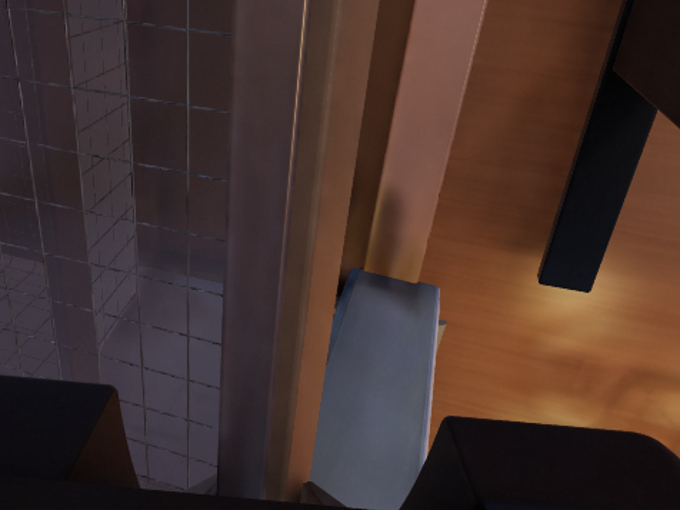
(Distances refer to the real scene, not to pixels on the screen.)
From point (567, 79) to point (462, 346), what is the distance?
39.9 cm

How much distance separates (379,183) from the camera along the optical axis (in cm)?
81.1

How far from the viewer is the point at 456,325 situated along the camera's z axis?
35.02 inches

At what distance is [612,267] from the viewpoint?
0.808m

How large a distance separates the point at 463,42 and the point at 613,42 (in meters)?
0.158

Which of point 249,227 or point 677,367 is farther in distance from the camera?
point 677,367

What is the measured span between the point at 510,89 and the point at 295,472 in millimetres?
682

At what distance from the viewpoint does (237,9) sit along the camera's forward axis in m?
0.077

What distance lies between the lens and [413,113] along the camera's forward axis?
29.65 inches

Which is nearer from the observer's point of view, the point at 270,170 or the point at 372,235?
the point at 270,170

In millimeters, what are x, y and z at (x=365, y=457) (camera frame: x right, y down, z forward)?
(22, 194, 559)

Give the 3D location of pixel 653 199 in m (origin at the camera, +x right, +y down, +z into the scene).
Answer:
(0.376, -0.067, 0.760)

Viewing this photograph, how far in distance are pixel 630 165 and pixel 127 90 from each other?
568 mm

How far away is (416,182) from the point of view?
793 millimetres

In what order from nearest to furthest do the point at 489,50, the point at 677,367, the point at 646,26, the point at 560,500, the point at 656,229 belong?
the point at 560,500, the point at 646,26, the point at 489,50, the point at 656,229, the point at 677,367

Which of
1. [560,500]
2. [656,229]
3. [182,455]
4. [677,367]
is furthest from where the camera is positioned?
[677,367]

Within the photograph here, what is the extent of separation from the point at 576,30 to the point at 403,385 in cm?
44.0

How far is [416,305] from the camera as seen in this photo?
81.1cm

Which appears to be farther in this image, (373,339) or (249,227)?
(373,339)

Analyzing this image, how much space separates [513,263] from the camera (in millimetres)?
830

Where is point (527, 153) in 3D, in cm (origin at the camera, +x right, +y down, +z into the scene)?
(23.0, -12.5, 76.0)

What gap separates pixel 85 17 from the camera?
267 mm

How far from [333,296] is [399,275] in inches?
28.92
